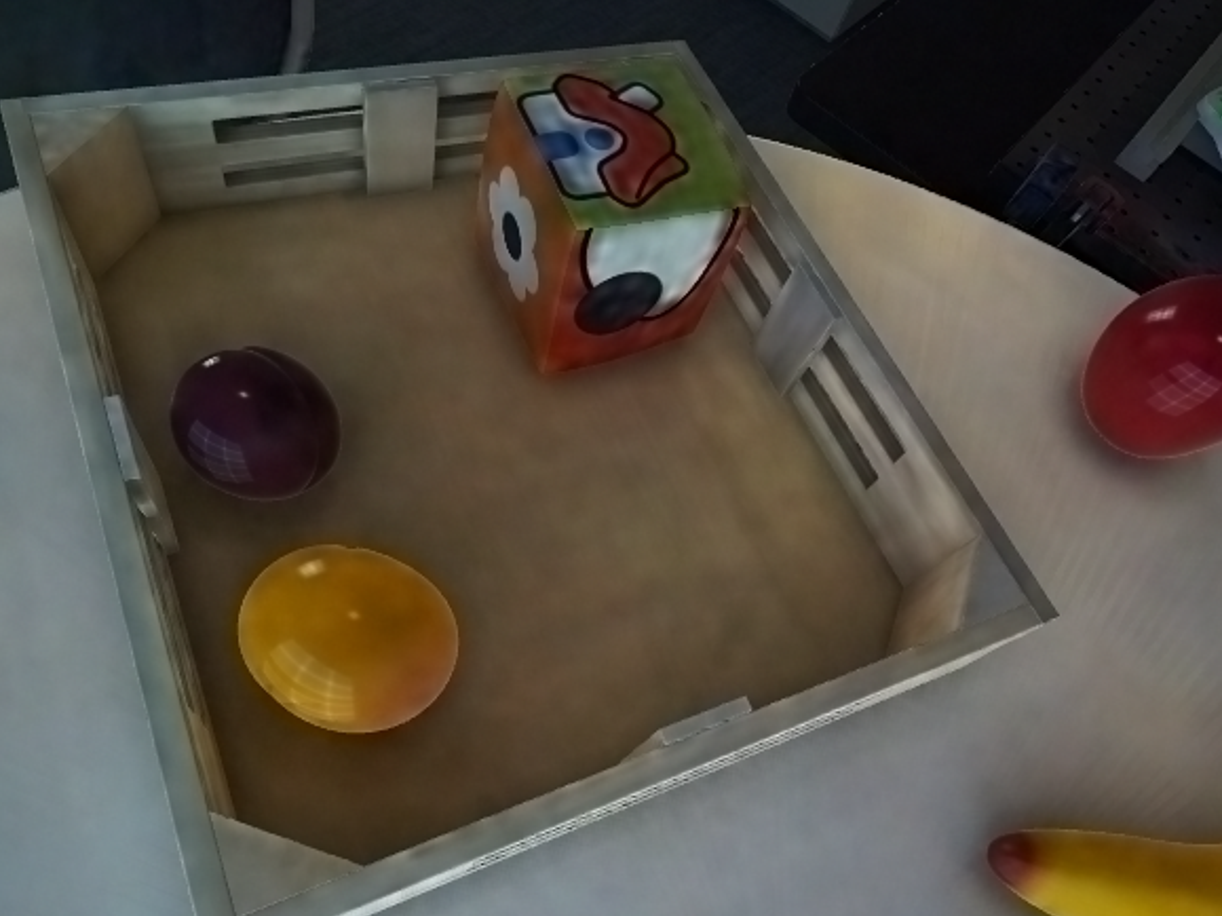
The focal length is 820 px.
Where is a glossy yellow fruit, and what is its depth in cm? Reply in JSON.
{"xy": [370, 642], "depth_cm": 22.6}
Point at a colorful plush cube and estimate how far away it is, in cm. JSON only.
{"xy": [579, 159], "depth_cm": 28.8}
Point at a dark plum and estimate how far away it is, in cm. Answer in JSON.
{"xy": [273, 433], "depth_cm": 25.8}
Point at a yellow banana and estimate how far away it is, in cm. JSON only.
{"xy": [1197, 879], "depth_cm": 26.8}
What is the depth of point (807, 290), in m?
0.329
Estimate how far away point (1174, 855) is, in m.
0.274
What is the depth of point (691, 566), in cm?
31.9
